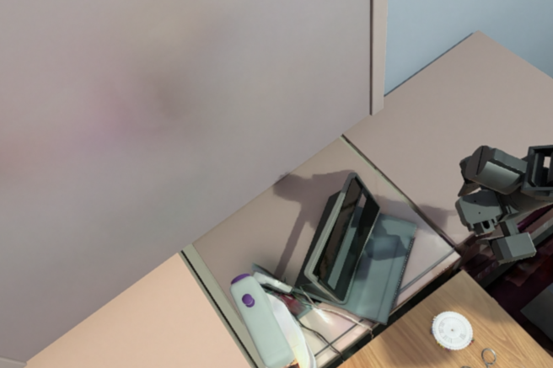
the teal tablet located at (371, 258) measured width ... 20.9 centimetres
the white round pin wheel located at (442, 336) aperture needed ... 7.8 centimetres
the white round pin wheel located at (442, 336) ↔ the teal tablet located at (371, 258) distance ... 21.4 centimetres
the white round pin wheel located at (442, 336) range from camera ... 101.8 centimetres
the teal tablet located at (371, 258) depth (from camera) ... 113.3 centimetres
